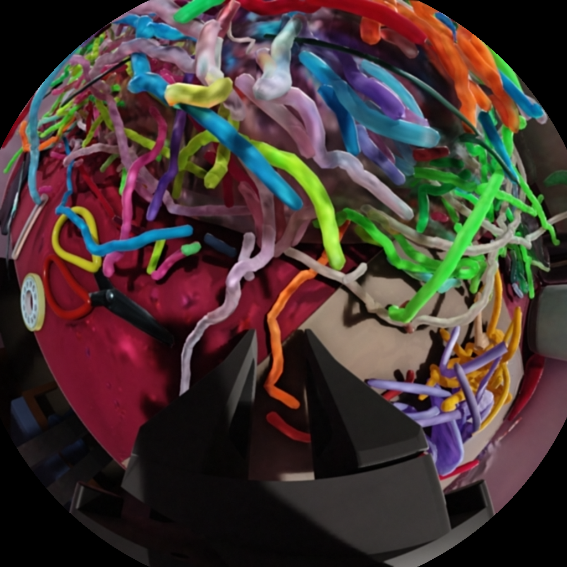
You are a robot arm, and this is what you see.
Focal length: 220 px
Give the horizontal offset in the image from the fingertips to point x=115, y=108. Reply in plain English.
Looks like 8.9 centimeters to the left.
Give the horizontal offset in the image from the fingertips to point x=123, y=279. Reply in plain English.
Looks like 10.7 centimeters to the left.
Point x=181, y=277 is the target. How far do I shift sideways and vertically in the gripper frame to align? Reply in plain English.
The in-plane displacement from the gripper axis to point x=181, y=277 amounts to 5.9 centimeters to the left and 2.2 centimeters up.
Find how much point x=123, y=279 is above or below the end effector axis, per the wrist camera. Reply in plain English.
2.2 centimeters up relative to the gripper axis.
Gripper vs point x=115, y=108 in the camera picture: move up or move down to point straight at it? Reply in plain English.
It has to go up to point at point x=115, y=108.
